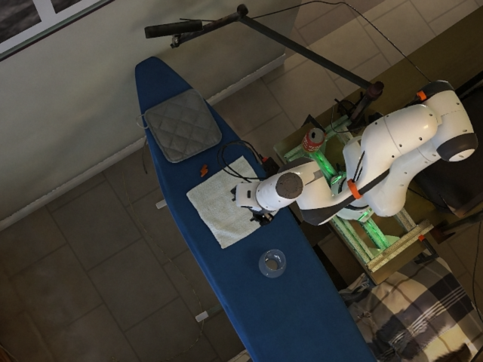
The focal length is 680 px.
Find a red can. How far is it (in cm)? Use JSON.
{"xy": [314, 141], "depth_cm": 228.7}
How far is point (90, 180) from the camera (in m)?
3.165
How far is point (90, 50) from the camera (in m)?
2.058
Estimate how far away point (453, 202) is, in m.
2.229
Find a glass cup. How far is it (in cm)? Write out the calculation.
Pixel: (276, 262)
Endpoints: (272, 249), (272, 278)
Apparent size = 278 − 249 = 29 px
Actual size ≈ 9.8 cm
Depth = focal length × actual size ÷ apparent size = 680 × 9.8 ÷ 29 = 229.8 cm
